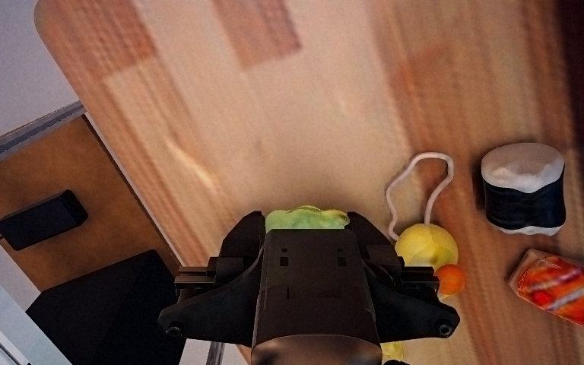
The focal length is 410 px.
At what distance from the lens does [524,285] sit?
0.706 ft

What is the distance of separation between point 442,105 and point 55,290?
0.795m

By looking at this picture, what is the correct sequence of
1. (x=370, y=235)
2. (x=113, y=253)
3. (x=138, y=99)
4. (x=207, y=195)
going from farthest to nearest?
(x=113, y=253), (x=207, y=195), (x=138, y=99), (x=370, y=235)

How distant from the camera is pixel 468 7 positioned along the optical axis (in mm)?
177

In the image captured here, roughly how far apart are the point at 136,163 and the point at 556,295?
0.222 m

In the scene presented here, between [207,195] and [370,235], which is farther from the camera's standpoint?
[207,195]

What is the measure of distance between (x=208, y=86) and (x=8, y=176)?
66.9cm

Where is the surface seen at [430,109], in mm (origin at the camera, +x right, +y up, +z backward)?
(66, 34, -195)

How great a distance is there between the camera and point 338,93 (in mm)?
192

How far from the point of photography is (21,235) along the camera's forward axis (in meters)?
0.699

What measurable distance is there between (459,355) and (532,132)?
0.481 ft

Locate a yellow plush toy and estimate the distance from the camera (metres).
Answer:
[413,251], 0.201 metres

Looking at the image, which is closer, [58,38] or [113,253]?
[58,38]

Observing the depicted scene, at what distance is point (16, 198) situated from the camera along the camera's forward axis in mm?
712

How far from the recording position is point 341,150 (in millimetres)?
203

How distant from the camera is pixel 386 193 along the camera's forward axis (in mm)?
208

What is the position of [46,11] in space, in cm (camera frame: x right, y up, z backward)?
(-10.5, 7.3, -17.7)

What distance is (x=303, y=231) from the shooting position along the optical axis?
5.00 inches
